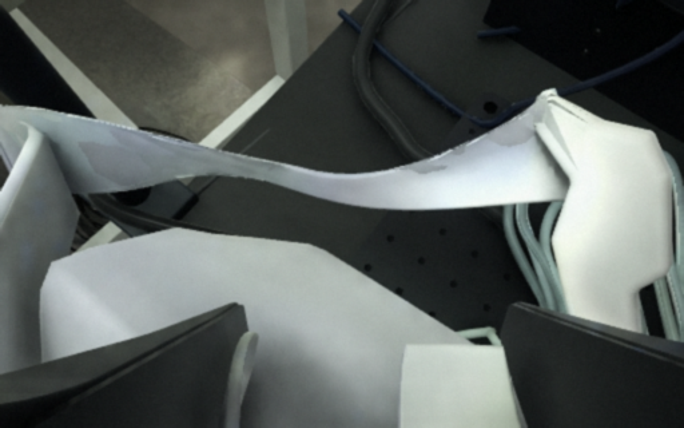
> How much further from the camera does pixel (x=177, y=20) appear to be than pixel (x=317, y=203)?
A: 95 cm
B: 151 cm
A
> please estimate depth for pixel (x=380, y=363)
A: 13 cm
B: 28 cm
C: 19 cm
D: 9 cm
A
> Check the photo: how much farther is pixel (x=253, y=110) than pixel (x=166, y=261)?
A: 86 cm
B: 43 cm
A
